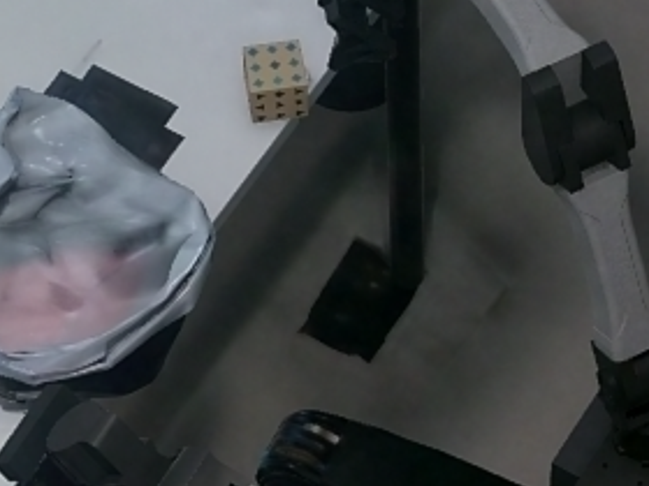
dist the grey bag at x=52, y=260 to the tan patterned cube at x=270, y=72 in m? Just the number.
0.29

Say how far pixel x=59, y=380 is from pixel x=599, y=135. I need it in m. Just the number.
0.57

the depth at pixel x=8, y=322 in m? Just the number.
3.93

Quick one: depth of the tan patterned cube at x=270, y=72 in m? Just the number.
4.02

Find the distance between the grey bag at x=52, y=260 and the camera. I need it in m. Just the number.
3.95

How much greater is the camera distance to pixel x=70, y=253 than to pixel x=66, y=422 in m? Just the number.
0.57

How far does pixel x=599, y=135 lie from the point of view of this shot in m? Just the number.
3.72

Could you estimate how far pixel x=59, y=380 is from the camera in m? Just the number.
3.81

